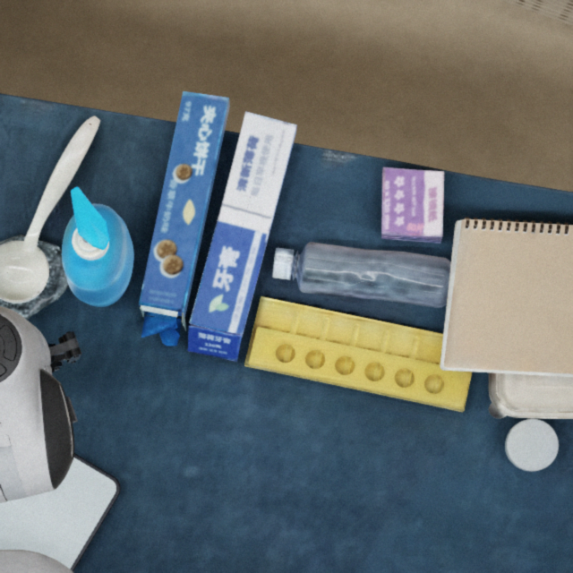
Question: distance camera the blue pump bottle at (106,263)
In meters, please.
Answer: approximately 2.06 m

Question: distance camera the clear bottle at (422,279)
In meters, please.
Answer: approximately 2.23 m

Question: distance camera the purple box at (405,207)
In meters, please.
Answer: approximately 2.25 m

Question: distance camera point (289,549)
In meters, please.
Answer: approximately 2.26 m

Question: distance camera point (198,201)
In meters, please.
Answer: approximately 2.24 m

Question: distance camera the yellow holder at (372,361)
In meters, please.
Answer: approximately 2.26 m

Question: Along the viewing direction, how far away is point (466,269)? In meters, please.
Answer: approximately 2.23 m

